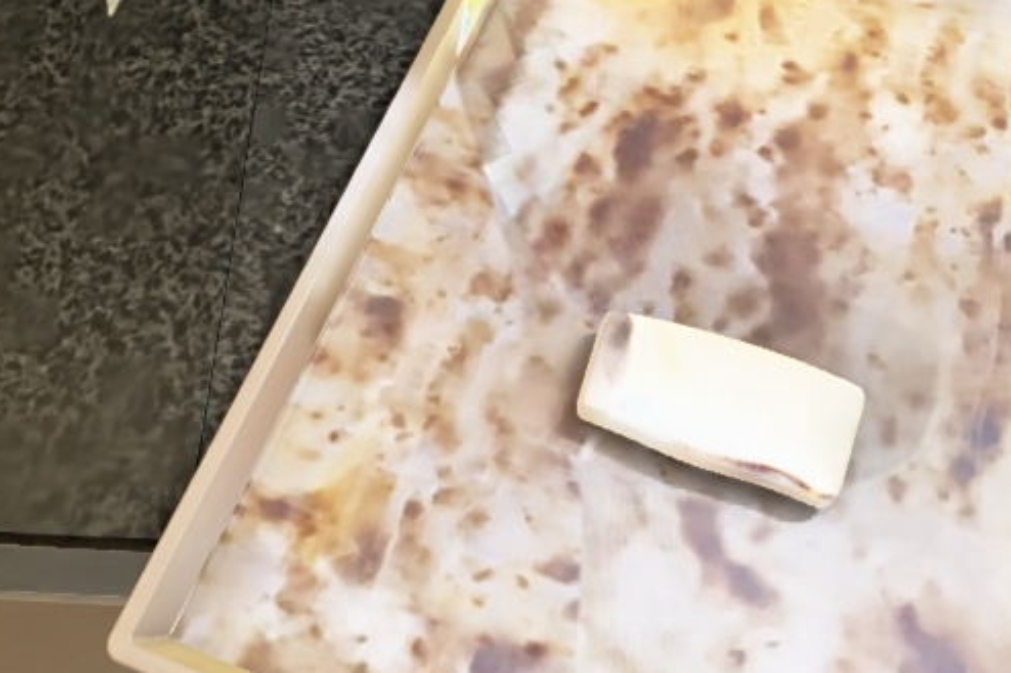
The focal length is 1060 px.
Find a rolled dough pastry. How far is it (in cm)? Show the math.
Location: (780, 401)
Edge pixels: (589, 359), (850, 448)
Apparent span = sqrt((850 - 589)^2 + (448 - 359)^2) = 276 px
Real span: about 12.6 cm
Depth = focal length * real span / apparent span = 1060 * 12.6 / 276 = 48.4 cm
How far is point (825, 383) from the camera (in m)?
0.51
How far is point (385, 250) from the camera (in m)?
0.58
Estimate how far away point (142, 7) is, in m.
0.68
